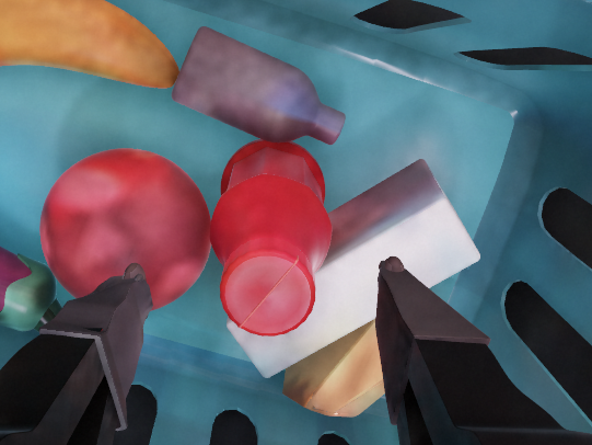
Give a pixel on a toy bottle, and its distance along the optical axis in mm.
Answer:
(231, 68), 213 mm

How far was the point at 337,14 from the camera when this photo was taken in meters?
0.211

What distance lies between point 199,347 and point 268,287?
0.318 feet

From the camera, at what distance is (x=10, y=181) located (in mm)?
244

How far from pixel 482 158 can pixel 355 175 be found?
3.7cm

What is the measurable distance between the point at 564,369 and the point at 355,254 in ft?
0.328

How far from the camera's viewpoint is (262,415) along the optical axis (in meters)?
0.258

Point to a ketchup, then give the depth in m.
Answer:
(270, 254), 0.171 m

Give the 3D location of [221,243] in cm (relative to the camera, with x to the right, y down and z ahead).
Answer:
(-1.8, 0.5, 19.8)

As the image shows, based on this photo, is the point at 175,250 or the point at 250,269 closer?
the point at 250,269

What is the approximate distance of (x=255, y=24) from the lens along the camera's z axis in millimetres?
229

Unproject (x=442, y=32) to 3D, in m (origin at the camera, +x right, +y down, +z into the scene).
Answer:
(0.032, -0.042, 0.185)

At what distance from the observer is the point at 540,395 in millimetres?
220

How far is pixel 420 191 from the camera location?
0.219 meters

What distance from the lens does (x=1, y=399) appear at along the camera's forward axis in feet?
0.408

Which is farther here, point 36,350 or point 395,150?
point 395,150

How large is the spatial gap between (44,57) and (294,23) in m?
0.067

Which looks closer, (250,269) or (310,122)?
(250,269)

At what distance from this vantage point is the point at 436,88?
23.6 cm
